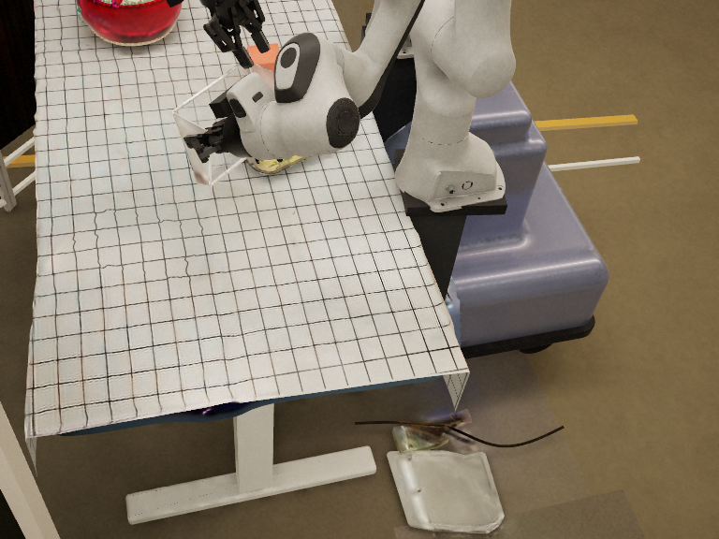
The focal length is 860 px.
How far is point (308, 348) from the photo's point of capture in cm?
146.9

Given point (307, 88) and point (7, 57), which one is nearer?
point (307, 88)

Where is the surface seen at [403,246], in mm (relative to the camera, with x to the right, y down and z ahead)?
(85, -44, 1642)

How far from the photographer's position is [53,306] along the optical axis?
1.480m

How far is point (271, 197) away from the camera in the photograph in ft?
5.566

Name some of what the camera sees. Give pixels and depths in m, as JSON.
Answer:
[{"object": "pale plastic lid", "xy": [449, 496], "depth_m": 2.097}]

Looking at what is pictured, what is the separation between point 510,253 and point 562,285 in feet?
0.491

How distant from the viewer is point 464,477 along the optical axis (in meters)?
2.134

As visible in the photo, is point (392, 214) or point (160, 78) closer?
point (392, 214)

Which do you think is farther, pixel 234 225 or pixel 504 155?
pixel 504 155

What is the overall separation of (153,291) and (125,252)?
109mm

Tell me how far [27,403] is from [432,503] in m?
1.071

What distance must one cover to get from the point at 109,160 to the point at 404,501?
1.053 meters

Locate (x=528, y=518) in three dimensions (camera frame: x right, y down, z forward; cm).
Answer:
(41.2, 60.8, 208.5)

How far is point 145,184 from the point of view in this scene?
1690mm

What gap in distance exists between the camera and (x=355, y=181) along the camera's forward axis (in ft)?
5.737

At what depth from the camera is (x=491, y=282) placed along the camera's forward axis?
205.4cm

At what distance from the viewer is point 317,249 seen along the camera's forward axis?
63.72 inches
